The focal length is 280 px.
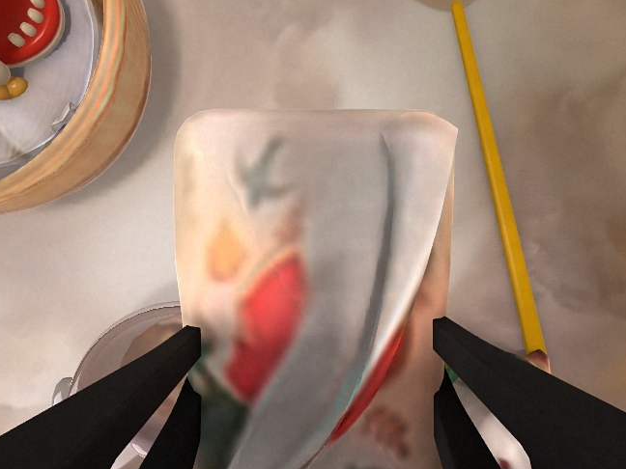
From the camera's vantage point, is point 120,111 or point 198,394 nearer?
point 198,394

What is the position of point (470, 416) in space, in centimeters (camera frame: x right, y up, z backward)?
(9.9, -11.3, -17.8)

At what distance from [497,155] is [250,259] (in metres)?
0.264

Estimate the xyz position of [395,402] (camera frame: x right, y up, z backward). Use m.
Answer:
(0.026, -0.052, -0.088)

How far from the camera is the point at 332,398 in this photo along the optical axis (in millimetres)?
87

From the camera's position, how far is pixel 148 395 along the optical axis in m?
0.065

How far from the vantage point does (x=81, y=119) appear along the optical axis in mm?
165

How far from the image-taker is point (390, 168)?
0.088 m

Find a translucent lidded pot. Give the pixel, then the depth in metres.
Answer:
[179, 304], 0.205 metres

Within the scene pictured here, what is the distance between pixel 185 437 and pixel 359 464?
5.3cm

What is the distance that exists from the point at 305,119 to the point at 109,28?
15.9 cm

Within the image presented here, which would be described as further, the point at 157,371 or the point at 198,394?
the point at 198,394

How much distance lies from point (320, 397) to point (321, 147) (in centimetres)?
7.7

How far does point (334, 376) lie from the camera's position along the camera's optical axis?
0.286 ft

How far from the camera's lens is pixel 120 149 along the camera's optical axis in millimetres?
212

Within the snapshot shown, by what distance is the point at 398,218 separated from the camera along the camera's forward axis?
0.250 feet

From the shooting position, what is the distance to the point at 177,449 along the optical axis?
0.275 ft

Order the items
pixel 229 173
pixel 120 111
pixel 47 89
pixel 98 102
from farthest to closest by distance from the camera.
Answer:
pixel 47 89 → pixel 120 111 → pixel 98 102 → pixel 229 173
